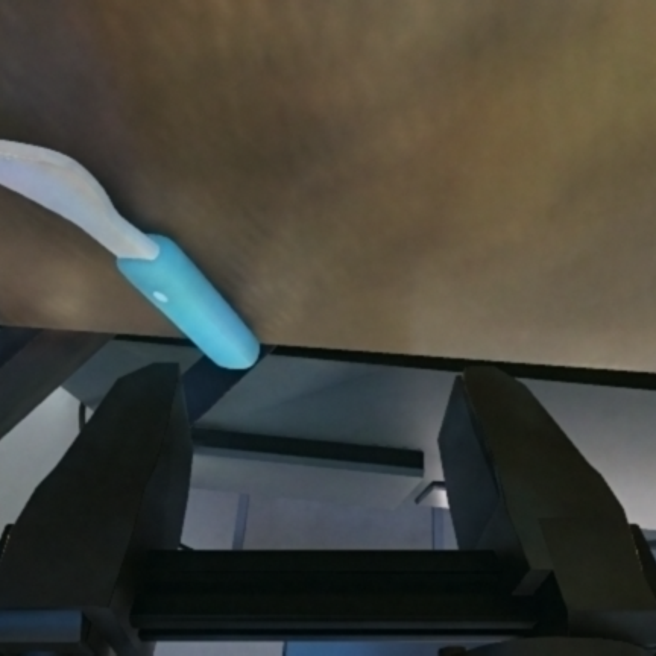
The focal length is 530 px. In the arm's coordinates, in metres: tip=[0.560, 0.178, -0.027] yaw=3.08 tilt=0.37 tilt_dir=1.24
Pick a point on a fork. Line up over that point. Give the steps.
Fork: pixel (23, 176)
Where the gripper would land: (322, 275)
Gap right in the picture ≈ -0.050 m
Gap up in the picture ≈ 0.038 m
Picture right, in the arm's axes = (cos(yaw), sin(yaw)) = (cos(3.08), sin(3.08)) = (-0.998, 0.062)
Picture up, in the arm's axes = (-sin(yaw), cos(yaw)) = (-0.062, -0.998)
Move = gap right * picture right + gap up * picture up = -0.050 * (-0.998, 0.062) + 0.038 * (-0.062, -0.998) = (0.048, -0.041) m
New position = tip + move = (0.560, 0.178) + (0.048, -0.041) = (0.608, 0.137) m
Distance to move = sqrt(0.048^2 + (-0.041)^2) = 0.063 m
Lined up to begin with (within 0.02 m)? 0.063 >= 0.02, so no
